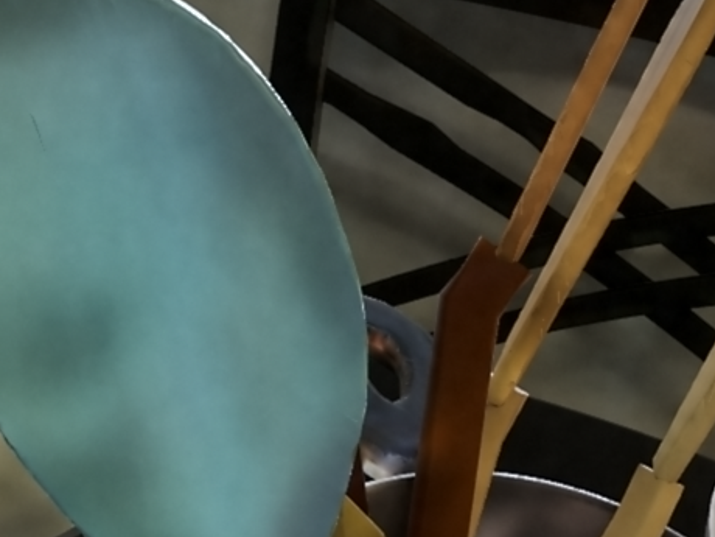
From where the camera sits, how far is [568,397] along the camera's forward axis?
3.240ft

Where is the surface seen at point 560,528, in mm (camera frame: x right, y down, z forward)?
(46, 59, 328)

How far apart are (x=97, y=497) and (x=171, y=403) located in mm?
19

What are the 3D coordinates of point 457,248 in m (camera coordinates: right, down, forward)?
(0.064, -0.013, 0.931)

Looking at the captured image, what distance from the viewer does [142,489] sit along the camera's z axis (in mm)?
240

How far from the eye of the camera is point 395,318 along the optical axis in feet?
1.65

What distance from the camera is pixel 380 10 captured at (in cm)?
75.6

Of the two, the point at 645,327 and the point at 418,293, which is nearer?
the point at 418,293

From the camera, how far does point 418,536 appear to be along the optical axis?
291 mm

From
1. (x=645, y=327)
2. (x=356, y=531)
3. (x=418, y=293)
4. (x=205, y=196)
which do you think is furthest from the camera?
(x=645, y=327)

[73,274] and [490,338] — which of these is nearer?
[73,274]

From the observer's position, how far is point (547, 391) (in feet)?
3.24

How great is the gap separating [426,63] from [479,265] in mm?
493

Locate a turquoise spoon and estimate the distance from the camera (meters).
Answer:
[58, 136], 0.208 meters

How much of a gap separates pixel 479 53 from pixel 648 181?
0.434 feet

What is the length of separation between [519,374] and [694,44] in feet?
0.25

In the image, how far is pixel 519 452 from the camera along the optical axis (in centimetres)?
57.5

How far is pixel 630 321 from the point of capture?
3.114 ft
